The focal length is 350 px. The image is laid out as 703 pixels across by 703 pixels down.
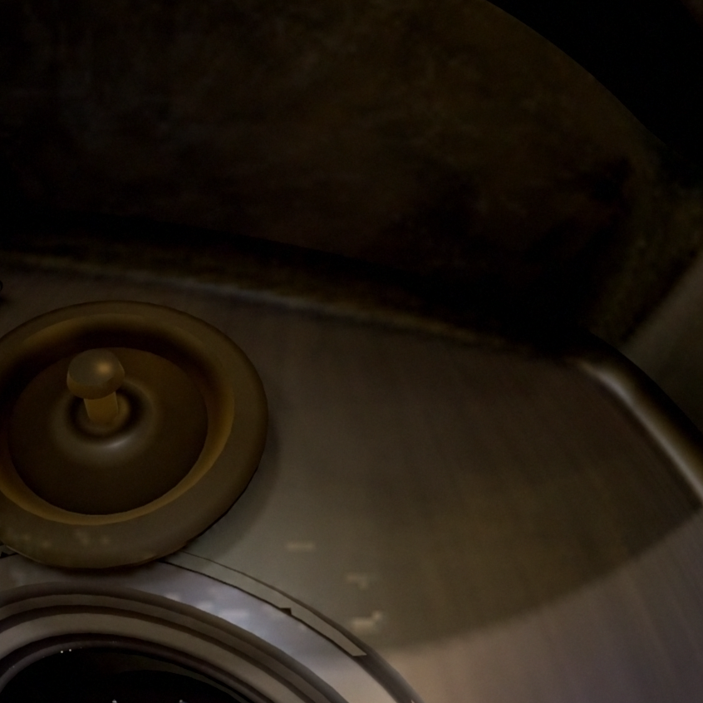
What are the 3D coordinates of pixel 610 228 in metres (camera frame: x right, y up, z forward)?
(0.158, 0.074, 0.165)

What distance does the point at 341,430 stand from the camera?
100 millimetres

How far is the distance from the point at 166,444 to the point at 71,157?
13.4cm

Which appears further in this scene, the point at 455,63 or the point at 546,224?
the point at 546,224

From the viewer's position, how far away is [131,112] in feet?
0.326

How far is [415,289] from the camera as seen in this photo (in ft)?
0.546

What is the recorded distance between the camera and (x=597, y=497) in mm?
103

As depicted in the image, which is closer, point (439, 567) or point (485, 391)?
point (439, 567)

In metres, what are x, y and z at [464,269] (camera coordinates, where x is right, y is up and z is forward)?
(0.057, 0.041, 0.166)

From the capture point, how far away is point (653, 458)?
13.6cm

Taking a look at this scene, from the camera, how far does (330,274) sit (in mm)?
154

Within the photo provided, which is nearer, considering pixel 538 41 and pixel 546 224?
pixel 538 41

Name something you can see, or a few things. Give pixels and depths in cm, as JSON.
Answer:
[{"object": "drain stopper", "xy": [98, 439], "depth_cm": 6.3}]

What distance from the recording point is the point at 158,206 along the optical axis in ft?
0.406

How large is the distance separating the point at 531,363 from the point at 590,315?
0.065m

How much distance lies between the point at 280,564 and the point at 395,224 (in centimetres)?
13.6

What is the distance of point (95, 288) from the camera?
11.4 centimetres

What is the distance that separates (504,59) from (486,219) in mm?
81
